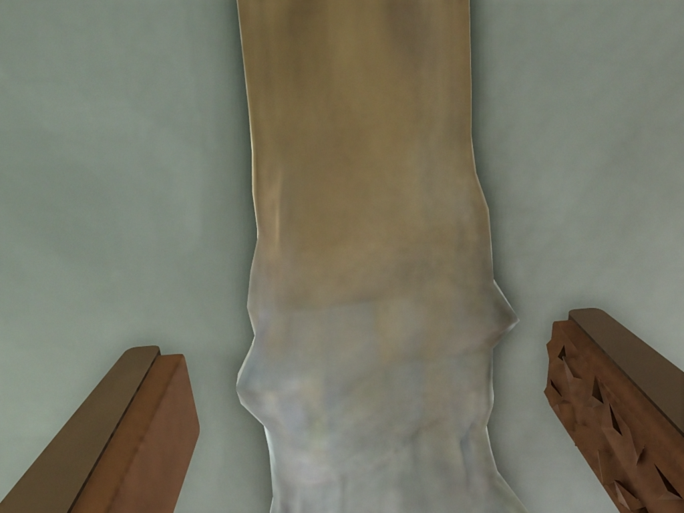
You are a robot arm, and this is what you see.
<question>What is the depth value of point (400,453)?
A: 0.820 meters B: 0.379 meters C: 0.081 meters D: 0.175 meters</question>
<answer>C</answer>
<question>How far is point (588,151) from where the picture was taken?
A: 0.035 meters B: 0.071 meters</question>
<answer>B</answer>
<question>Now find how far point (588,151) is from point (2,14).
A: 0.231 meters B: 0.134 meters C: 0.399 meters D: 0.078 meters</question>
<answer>D</answer>
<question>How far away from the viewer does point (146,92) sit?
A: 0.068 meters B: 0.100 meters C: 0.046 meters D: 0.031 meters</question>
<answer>A</answer>
